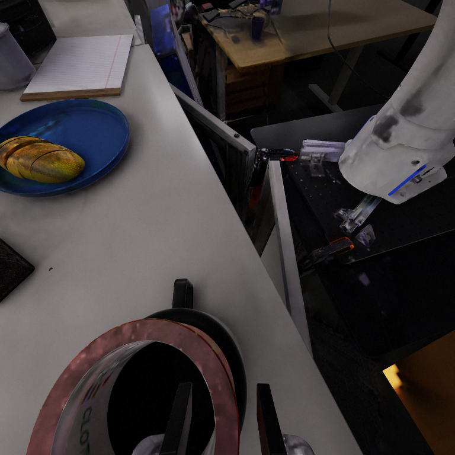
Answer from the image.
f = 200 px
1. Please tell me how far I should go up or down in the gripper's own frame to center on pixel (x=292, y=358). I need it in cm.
5.2 centimetres down
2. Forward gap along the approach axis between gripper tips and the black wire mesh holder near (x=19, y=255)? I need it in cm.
Approximately 16.3 centimetres
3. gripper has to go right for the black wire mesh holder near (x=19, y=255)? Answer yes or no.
No
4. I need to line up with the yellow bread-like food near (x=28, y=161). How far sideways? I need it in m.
0.312 metres left
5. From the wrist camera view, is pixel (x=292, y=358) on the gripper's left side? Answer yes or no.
No
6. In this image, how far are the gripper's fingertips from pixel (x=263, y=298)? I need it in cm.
Approximately 14.7 centimetres
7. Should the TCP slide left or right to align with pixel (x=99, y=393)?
Left
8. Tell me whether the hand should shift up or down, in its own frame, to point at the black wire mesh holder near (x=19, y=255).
Up
